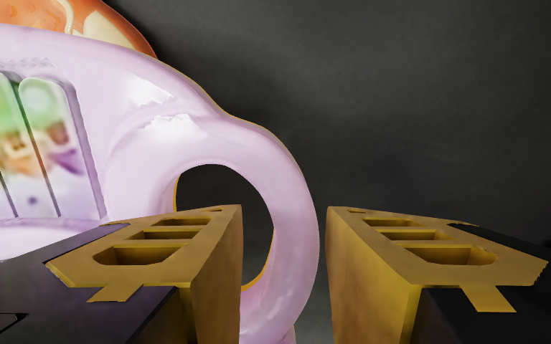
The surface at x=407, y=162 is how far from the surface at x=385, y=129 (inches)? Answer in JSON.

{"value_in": 1}

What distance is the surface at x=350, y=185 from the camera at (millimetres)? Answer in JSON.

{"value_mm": 198}

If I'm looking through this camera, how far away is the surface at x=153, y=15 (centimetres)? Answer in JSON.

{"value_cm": 16}

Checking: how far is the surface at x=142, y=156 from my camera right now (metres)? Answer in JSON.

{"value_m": 0.08}

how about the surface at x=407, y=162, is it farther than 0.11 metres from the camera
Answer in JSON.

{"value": true}

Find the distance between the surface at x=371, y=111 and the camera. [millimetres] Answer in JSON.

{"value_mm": 182}

